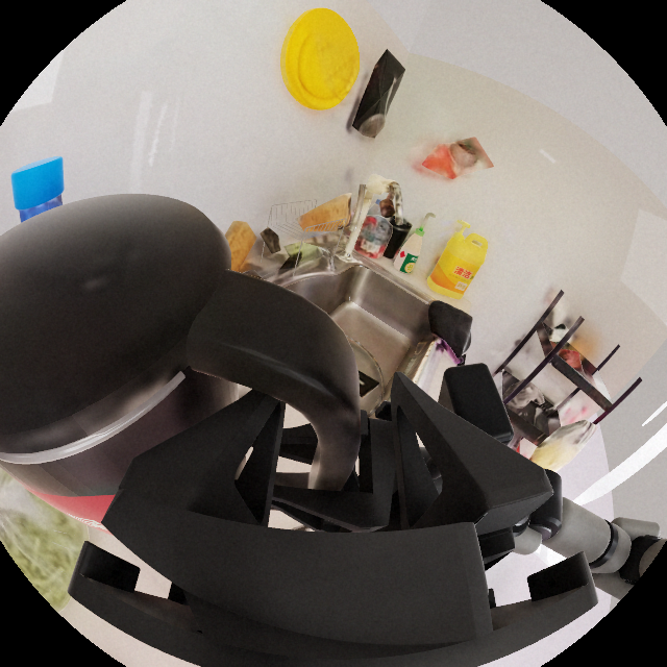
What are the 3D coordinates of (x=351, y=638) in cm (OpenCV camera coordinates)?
(0.3, 4.3, 2.0)

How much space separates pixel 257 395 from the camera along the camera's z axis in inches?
3.24

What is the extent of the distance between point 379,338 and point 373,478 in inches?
28.27

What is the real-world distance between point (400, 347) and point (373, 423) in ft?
2.295

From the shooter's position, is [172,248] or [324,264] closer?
[172,248]

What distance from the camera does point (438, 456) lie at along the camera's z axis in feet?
0.200

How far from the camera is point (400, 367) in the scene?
0.767 meters

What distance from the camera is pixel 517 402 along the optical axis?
82.3 cm

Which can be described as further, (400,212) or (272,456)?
(400,212)

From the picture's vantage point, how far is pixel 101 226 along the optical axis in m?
0.069

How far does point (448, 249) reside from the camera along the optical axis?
0.804 meters

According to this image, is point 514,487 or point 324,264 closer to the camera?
point 514,487

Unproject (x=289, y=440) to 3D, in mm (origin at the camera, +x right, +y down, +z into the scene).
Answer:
(-28, 66, 158)

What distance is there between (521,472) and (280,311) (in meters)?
0.073

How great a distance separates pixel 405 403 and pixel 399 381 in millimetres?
12

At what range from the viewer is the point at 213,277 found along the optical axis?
70mm

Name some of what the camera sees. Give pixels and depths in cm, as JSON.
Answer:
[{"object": "tap", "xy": [365, 202], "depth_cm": 72.8}, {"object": "dish soap bottle", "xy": [411, 248], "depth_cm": 86.0}, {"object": "yellow jug", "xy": [455, 269], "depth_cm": 82.1}, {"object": "dark cloth", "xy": [450, 335], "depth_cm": 67.0}]

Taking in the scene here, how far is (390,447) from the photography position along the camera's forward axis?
153mm
